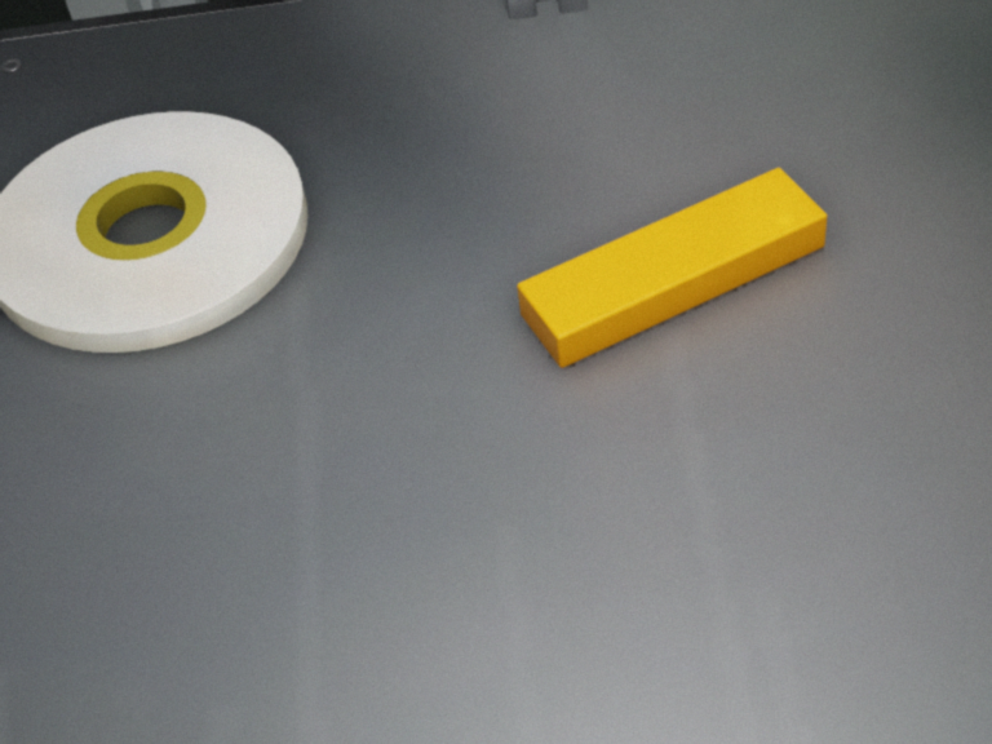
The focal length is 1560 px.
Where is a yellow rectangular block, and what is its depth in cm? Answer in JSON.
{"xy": [566, 310], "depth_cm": 46.5}
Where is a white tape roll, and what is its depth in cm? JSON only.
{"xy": [40, 242], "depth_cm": 51.4}
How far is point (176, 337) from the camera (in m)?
0.49
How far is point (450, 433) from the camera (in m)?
0.46
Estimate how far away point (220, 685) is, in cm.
41.1
